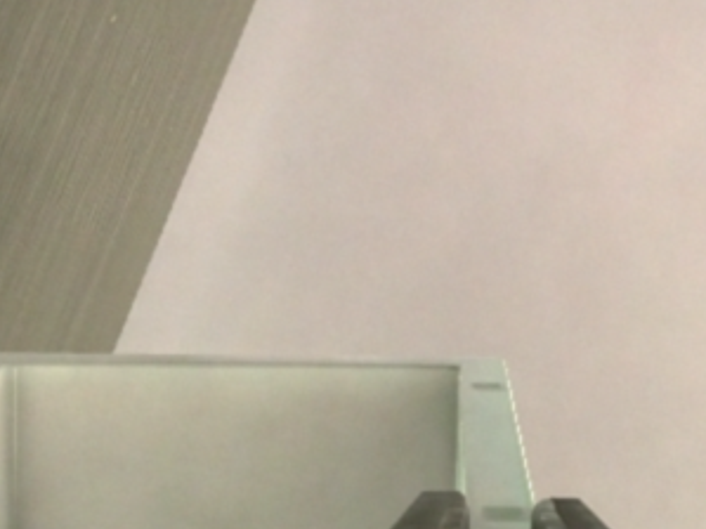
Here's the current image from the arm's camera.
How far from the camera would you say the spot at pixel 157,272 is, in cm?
61.3

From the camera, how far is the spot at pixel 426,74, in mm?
598

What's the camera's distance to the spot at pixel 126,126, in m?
0.518

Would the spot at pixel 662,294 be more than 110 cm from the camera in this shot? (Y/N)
N.

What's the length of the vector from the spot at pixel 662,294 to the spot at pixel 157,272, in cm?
20.6

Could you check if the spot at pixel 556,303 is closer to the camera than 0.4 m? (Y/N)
N.

